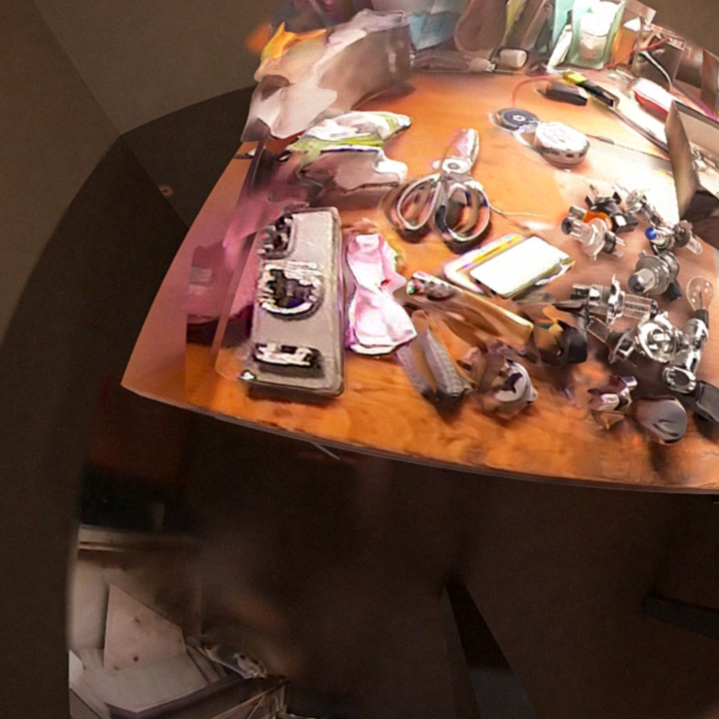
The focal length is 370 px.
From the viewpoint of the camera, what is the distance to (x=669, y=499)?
760 millimetres

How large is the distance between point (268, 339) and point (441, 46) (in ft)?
1.716

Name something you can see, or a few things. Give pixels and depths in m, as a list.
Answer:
- white flat block (519, 270): 0.271 m
- grey rectangular tray (281, 347): 0.273 m
- scissors (460, 162): 0.338 m
- automotive bulb (622, 227): 0.264 m
- crumpled bag (296, 65): 0.383 m

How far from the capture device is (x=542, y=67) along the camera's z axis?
15.94 inches

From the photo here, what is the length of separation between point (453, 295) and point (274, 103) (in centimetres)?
31.5

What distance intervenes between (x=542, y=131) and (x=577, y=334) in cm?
27.1

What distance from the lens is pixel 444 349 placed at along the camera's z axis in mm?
255

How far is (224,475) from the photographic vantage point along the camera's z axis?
104.6 cm

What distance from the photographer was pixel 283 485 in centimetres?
100.5

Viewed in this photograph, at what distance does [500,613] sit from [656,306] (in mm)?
911

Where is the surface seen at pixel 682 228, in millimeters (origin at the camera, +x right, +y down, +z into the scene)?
(311, -127, 239)

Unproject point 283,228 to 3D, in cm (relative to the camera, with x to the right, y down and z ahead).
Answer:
(-7.2, -12.4, 32.6)

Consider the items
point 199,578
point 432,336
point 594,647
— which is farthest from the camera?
point 199,578

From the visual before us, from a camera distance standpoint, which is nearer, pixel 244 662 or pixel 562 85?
pixel 562 85

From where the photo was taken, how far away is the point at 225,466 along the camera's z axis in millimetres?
1057

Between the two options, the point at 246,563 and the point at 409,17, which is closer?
the point at 409,17

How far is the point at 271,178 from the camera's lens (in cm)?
35.8

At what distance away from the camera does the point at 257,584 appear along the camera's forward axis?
893 millimetres
